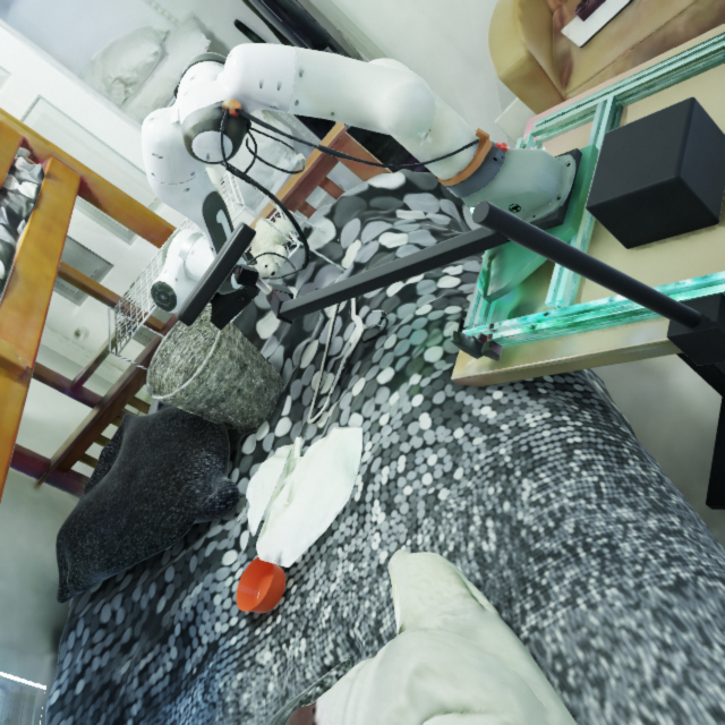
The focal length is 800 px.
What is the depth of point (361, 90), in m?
1.351
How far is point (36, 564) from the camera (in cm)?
260.8
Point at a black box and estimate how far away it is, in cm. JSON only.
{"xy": [660, 155], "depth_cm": 124.9}
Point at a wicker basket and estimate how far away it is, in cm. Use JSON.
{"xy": [246, 421], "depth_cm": 206.8}
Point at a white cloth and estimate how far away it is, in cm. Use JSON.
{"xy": [291, 502], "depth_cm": 166.8}
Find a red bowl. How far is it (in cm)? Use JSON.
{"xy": [262, 581], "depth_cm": 170.7}
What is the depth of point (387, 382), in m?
1.721
